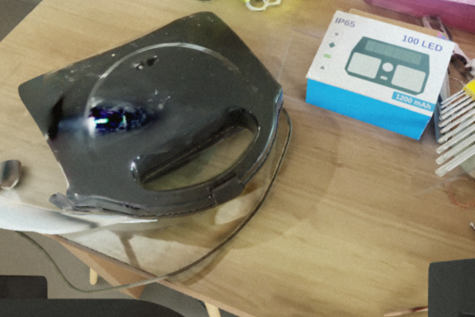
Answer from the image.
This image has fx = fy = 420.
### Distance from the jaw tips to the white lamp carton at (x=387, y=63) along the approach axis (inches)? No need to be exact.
14 in.

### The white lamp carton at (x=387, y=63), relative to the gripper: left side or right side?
Right.

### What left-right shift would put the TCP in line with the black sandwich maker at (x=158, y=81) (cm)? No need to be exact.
Left by 10 cm.

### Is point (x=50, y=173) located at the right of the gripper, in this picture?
No.

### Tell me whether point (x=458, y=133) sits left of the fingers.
No.

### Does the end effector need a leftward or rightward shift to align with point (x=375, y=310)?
Right.

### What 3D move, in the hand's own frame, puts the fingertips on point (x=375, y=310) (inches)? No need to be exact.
Right by 4 in / down by 5 in / forward by 11 in.

